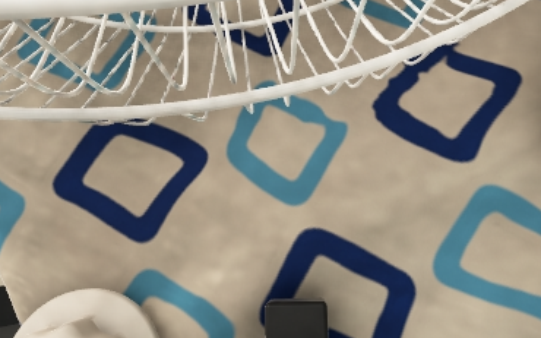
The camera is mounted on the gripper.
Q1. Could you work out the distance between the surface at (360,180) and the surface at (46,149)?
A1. Around 5.2 inches

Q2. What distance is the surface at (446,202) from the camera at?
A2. Around 5.1 inches

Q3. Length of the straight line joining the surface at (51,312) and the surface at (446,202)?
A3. Around 6.0 inches

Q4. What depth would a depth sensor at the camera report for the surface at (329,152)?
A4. Around 5.6 inches

